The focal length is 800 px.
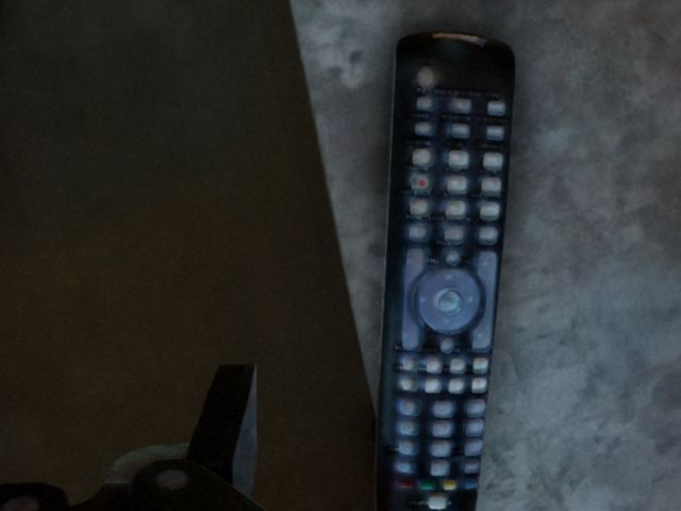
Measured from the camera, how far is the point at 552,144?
1.083 ft

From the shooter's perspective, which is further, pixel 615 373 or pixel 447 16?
pixel 615 373

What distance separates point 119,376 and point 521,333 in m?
0.656

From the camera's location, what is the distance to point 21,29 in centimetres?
82.2

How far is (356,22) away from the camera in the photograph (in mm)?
314

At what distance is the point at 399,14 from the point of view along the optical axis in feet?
1.033

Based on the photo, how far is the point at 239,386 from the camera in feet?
0.461

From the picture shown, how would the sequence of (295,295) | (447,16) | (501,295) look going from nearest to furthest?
(447,16)
(501,295)
(295,295)

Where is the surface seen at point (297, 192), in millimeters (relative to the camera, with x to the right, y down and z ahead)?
(-47, -70, 877)

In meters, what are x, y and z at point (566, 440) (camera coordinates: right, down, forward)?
(0.101, 0.083, 0.358)

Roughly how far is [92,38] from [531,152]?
629 mm

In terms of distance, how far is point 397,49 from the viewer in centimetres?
30.6

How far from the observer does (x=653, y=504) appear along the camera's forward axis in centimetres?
36.8

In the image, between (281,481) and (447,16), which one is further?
(281,481)

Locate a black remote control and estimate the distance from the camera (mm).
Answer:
(459,273), 313 mm

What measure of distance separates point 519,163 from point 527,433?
0.396 feet

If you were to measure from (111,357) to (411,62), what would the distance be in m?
0.687

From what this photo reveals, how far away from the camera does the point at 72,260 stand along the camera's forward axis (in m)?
0.874
